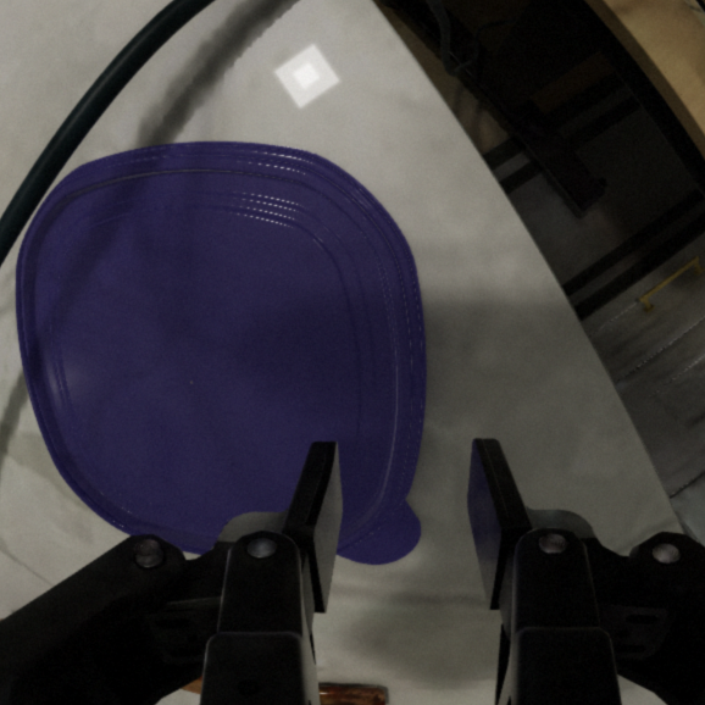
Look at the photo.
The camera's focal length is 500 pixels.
Approach-axis distance from fingertips to the spot at pixel 475,371, please. In cm, please.
Roughly 6.2 cm.

how should the end effector move to reach the spot at pixel 451,321, relative to itself
In cm, please.
1.7 cm right / 2.3 cm up / 6.2 cm forward.

To point the jaws dead-on at the spot at pixel 472,198, how much should they move horizontally and vertically in the gripper frame? In cm, please.
2.3 cm right / 6.5 cm up.

Do I correct left or right to get aligned with the spot at pixel 475,371?
Right.

